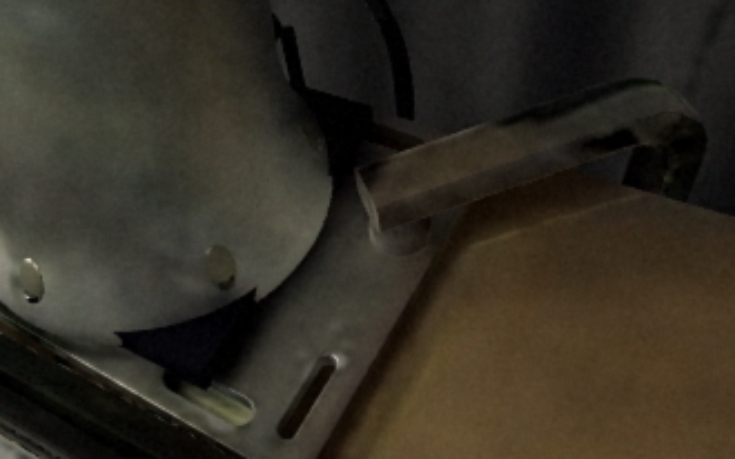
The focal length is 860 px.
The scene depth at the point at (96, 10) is 167 mm.
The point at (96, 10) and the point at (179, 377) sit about 113 mm from each other.
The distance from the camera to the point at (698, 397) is 244 mm.
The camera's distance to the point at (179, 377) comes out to 239 mm.
